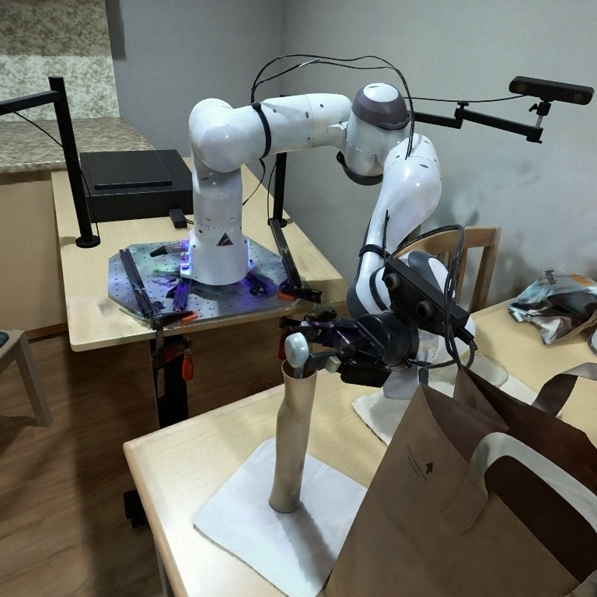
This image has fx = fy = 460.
From the surface at (279, 376) to the snack bag at (553, 293) it is 1213 millimeters.
The measuring spoon at (295, 352) sits 521 millimeters from the camera.
A string stretched from the surface at (528, 247) to the measuring spoon at (295, 352) would measure 1316 millimeters.
In this image, the depth of the snack bag at (553, 293) is roughly 1145 millimeters.
